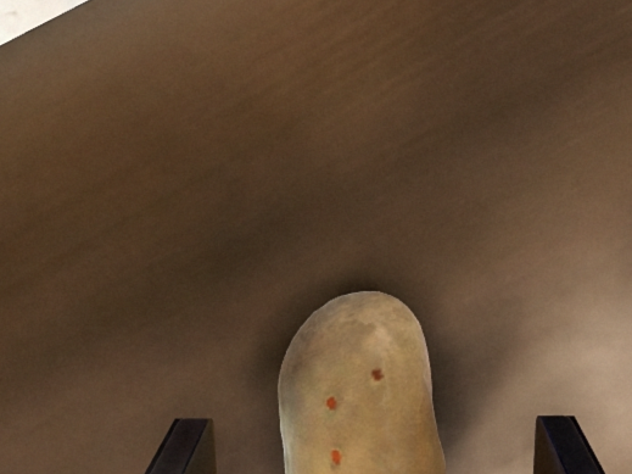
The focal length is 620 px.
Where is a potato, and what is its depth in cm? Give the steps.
Position in the image: (330, 400)
Edges: (279, 405), (432, 393)
Apparent size = √((432 − 279)² + (405 − 393)²) = 153 px
Physical size ≈ 3.4 cm
Depth = focal length × physical size ÷ apparent size = 620 × 3.4 ÷ 153 = 13.8 cm
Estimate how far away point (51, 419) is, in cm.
16.4
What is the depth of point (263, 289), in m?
0.166
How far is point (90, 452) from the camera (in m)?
0.163
